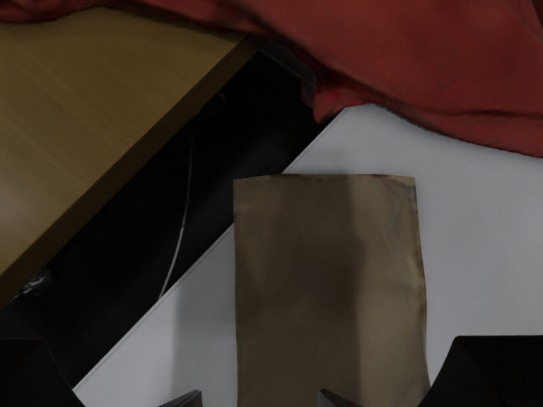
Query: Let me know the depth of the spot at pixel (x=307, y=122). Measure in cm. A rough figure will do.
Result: About 106 cm
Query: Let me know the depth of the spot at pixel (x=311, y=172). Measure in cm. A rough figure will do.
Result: About 24 cm
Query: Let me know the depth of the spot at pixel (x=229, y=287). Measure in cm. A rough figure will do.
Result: About 22 cm
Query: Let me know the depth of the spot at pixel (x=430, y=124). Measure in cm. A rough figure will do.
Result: About 24 cm
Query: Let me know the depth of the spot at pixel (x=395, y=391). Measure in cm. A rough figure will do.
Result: About 21 cm
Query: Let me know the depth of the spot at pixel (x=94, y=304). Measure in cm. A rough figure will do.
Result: About 91 cm
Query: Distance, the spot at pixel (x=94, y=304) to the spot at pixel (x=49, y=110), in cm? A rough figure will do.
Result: About 78 cm
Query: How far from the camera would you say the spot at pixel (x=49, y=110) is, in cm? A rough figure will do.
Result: About 25 cm
